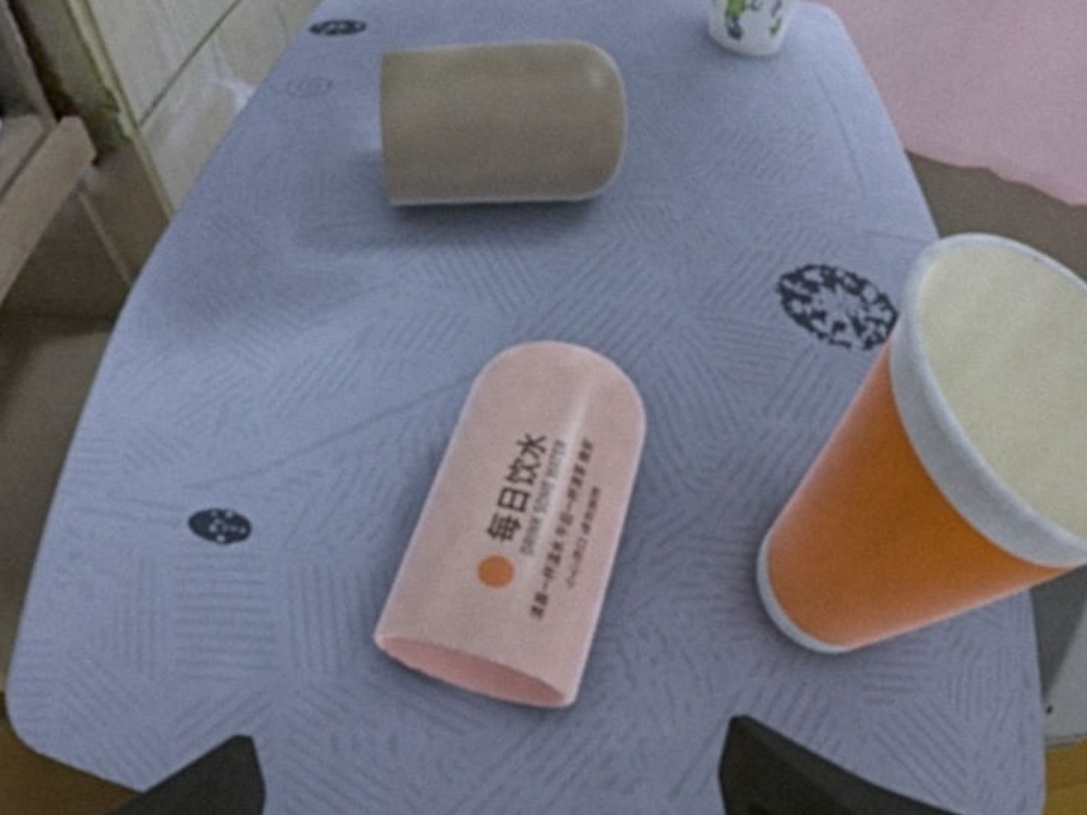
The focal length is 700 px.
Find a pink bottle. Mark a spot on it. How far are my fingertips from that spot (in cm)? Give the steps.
Where the fingertips would meet: at (491, 765), depth ≈ 10.1 cm
Pink bottle: at (474, 597), depth ≈ 17.3 cm
Ahead = object depth - fingertip depth = 17.3 - 10.1 = 7.2 cm
Right of the fingertips ≈ -0.5 cm
Down from the fingertips ≈ -0.8 cm
Distance = √(ahead² + right² + down²) = √(7.2² + (-0.5)² + (-0.8)²) = 7.3 cm
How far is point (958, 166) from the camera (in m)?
1.03
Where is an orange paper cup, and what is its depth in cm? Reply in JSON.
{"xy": [1059, 451], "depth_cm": 15.7}
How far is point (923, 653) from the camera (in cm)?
22.1
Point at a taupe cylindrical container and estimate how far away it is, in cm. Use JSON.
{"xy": [493, 133], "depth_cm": 27.8}
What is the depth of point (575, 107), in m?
0.28
